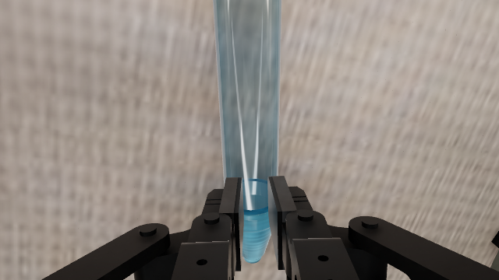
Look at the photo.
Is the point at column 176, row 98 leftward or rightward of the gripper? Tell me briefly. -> Left for the point at column 176, row 98.
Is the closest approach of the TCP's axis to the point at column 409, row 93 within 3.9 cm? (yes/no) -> no
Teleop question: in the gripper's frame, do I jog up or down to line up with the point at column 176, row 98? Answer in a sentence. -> In the end effector's frame, the vertical direction toward the point at column 176, row 98 is up.
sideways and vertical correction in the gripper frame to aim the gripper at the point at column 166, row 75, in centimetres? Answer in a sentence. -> In the gripper's own frame, pointing the fingers straight at the point at column 166, row 75 calls for a shift of 4.2 cm to the left and 5.0 cm up.
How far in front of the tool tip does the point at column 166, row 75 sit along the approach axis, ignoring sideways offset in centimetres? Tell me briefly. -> The point at column 166, row 75: 4.0 cm.
